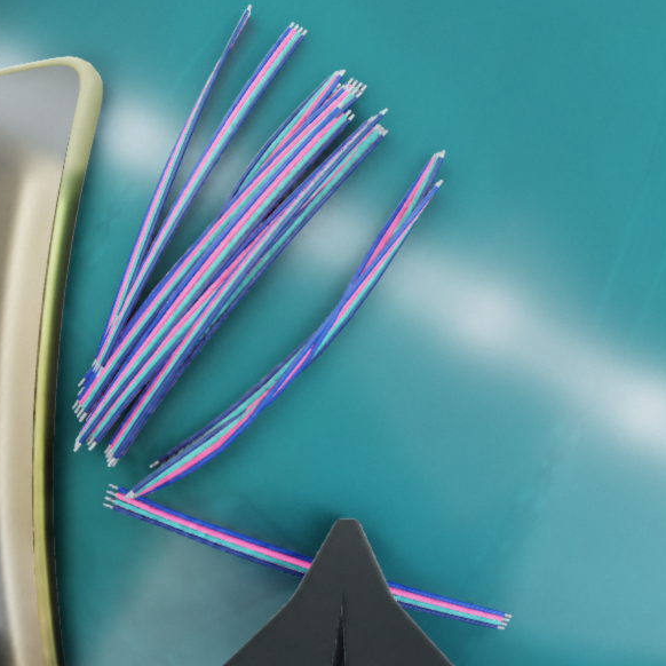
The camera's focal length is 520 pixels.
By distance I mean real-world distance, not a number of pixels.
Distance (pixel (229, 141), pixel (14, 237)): 5.7 cm
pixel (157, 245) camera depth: 11.0 cm
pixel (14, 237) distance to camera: 10.6 cm
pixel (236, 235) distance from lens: 10.7 cm
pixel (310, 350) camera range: 10.8 cm
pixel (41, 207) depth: 10.6 cm
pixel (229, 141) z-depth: 11.2 cm
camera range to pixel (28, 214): 10.6 cm
